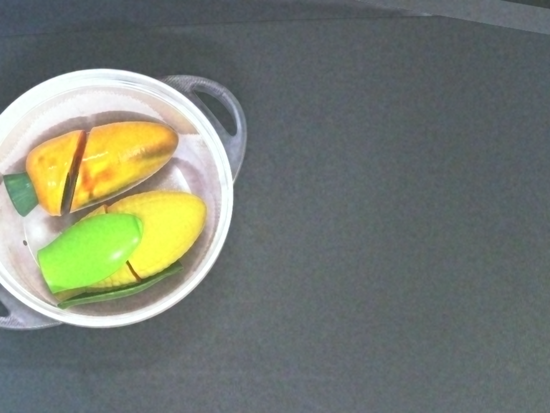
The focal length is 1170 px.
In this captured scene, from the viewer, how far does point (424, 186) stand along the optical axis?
58.6cm

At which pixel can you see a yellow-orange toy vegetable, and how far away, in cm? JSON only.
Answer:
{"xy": [58, 178], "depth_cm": 53.7}

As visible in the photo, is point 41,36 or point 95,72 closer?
point 95,72

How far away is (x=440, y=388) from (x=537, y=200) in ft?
0.349

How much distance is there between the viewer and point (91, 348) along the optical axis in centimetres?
56.0

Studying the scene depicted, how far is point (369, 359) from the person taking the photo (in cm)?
56.7

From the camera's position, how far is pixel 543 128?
23.43 inches

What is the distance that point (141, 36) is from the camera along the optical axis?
1.947 feet

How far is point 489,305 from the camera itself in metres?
0.575

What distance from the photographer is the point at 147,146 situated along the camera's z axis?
55.0cm

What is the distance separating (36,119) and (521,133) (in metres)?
0.240

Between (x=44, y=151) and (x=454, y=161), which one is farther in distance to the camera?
(x=454, y=161)

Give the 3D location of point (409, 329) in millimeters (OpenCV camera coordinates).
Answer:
(65, 60, 571)

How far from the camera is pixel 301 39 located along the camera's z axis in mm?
598

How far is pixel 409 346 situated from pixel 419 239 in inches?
2.10

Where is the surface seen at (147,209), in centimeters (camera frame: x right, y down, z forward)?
(-5.7, 0.1, 52.9)

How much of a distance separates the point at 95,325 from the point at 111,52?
15.4 cm
